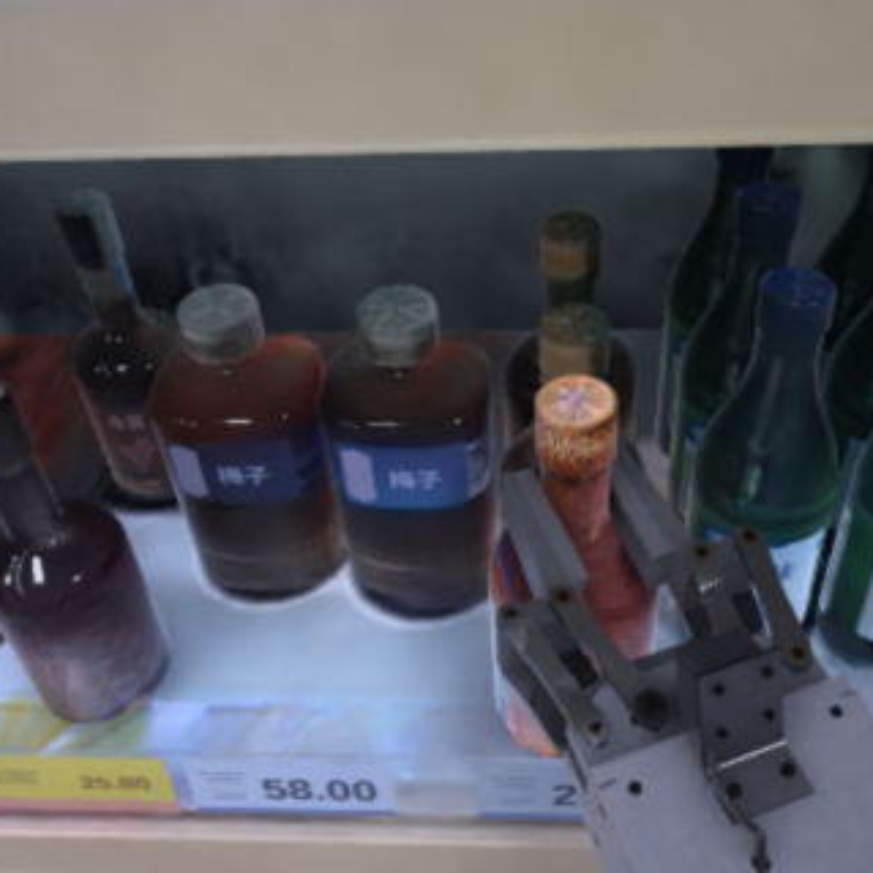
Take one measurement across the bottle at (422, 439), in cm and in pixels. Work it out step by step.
Actual size ≈ 8.2 cm
Edge pixels: (324, 445), (493, 436)
Size in the image = sqrt((493 - 324)^2 + (445 - 436)^2) = 169 px
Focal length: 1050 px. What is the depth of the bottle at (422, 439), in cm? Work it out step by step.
Distance = focal length * actual size / size in the image = 1050 * 8.2 / 169 = 50.9 cm
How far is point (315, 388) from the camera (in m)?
0.52
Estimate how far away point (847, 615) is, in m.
0.50
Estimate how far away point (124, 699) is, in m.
0.51
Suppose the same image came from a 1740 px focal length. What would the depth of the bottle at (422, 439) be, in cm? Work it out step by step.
Distance = focal length * actual size / size in the image = 1740 * 8.2 / 169 = 84.4 cm
